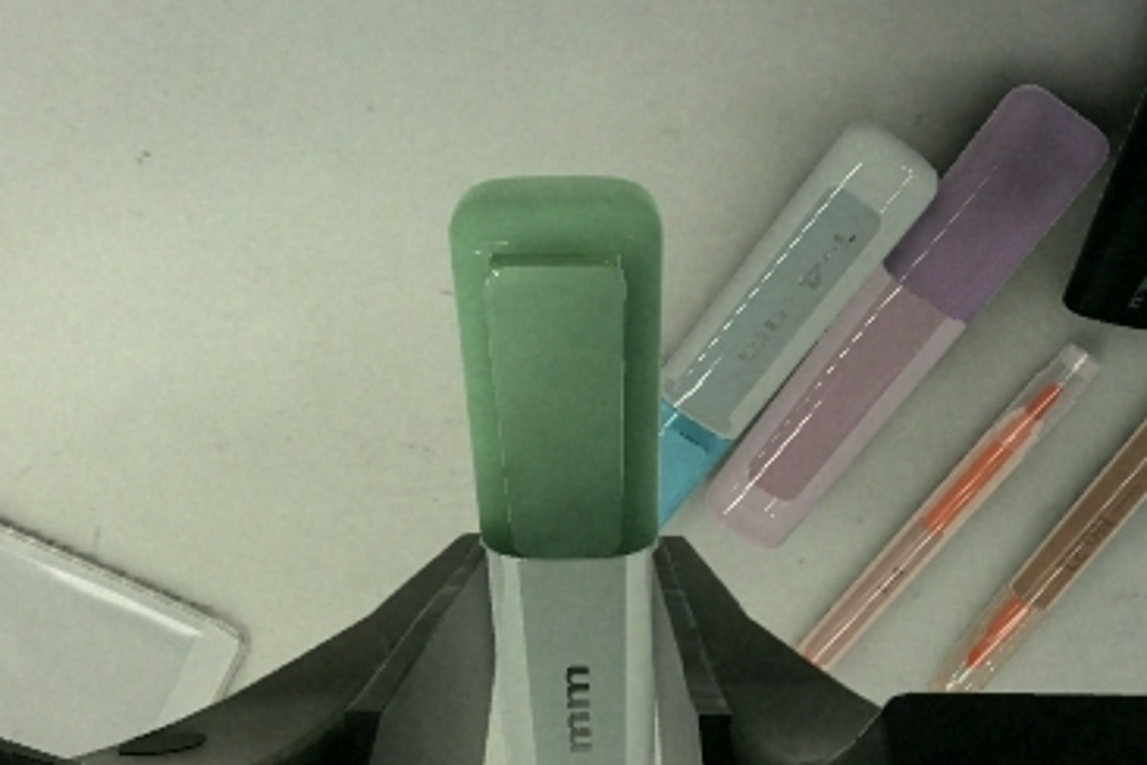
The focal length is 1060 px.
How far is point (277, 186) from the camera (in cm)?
23.5
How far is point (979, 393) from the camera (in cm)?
25.4
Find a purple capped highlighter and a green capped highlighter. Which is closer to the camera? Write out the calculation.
Purple capped highlighter: pixel (844, 421), depth ≈ 24.0 cm
Green capped highlighter: pixel (597, 685), depth ≈ 14.6 cm
Depths: 14.6 < 24.0
Closer: green capped highlighter
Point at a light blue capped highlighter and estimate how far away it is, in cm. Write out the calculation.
Location: (744, 368)
Edges: (693, 420), (904, 144)
Size in pixels = √((904 − 693)² + (420 − 144)²) = 347 px
Actual size ≈ 7.3 cm
Depth = focal length × actual size / size in pixels = 1060 × 7.3 / 347 = 22.3 cm
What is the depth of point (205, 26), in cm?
21.8
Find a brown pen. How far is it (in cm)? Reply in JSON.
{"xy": [1095, 531], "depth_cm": 25.9}
